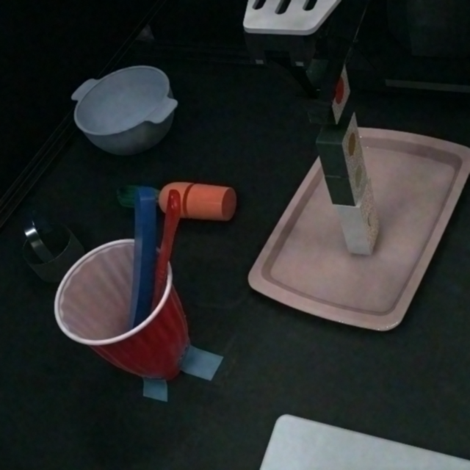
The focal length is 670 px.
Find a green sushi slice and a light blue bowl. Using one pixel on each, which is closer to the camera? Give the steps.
Green sushi slice: at (344, 191), depth ≈ 54.0 cm
Light blue bowl: at (128, 113), depth ≈ 85.1 cm
Depths: 54.0 < 85.1
Closer to the camera: green sushi slice
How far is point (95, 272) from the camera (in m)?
0.57
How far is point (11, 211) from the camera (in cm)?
79.0
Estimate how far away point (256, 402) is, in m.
0.56
